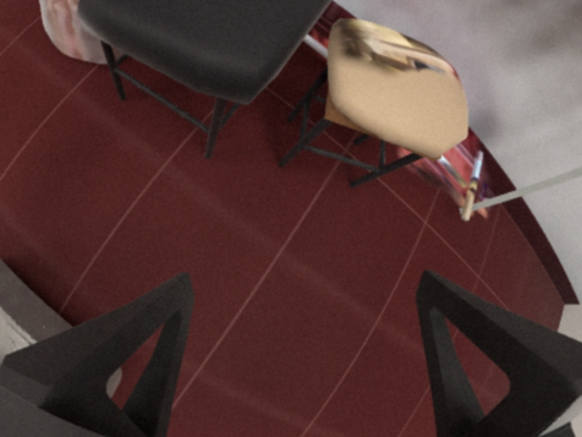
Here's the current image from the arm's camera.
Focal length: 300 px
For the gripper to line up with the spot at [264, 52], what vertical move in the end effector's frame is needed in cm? 8.8 cm up
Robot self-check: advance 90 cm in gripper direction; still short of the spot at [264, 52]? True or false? False
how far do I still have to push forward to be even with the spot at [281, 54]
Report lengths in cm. About 41.3 cm
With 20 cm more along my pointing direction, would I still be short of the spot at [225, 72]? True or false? True
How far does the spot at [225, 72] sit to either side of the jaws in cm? 10.8 cm to the left
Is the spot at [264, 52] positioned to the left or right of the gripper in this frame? Left
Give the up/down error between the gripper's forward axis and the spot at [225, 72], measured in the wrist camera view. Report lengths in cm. 5.9 cm up
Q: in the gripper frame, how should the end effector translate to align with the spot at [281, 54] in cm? 2.8 cm to the left and 8.5 cm up
